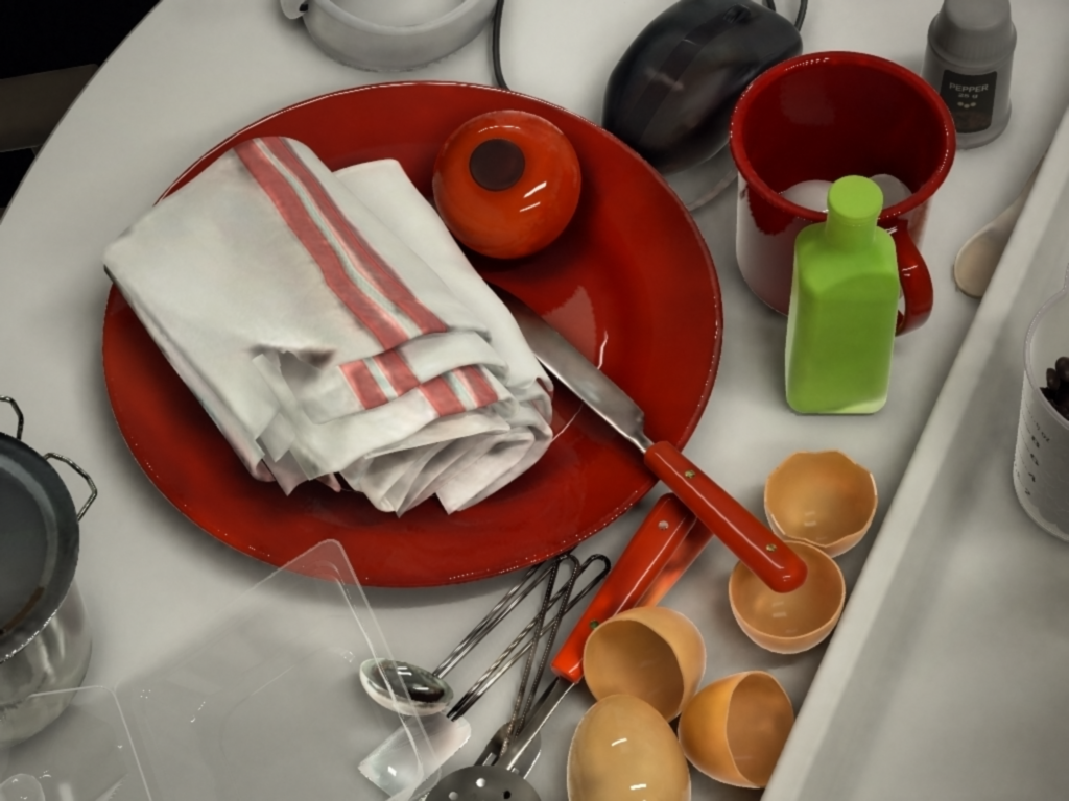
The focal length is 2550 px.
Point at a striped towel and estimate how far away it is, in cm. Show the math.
Location: (303, 349)
Endpoints: (205, 409), (417, 255)
Span in the image = √((417 - 205)² + (409 - 255)²) = 262 px
True span ≈ 10.5 cm
Depth = focal length × true span / span in the image = 2550 × 10.5 / 262 = 102.2 cm
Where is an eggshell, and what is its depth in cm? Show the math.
Location: (806, 502)
Endpoints: (766, 480), (873, 517)
Span in the image = √((873 - 766)² + (517 - 480)²) = 113 px
True span ≈ 4.5 cm
Depth = focal length × true span / span in the image = 2550 × 4.5 / 113 = 101.5 cm
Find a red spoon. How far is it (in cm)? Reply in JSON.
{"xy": [651, 533], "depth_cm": 100.4}
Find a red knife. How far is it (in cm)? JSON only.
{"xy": [755, 547], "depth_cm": 97.2}
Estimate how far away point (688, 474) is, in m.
1.001
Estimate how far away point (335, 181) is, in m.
1.053
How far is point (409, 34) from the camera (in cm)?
114.8
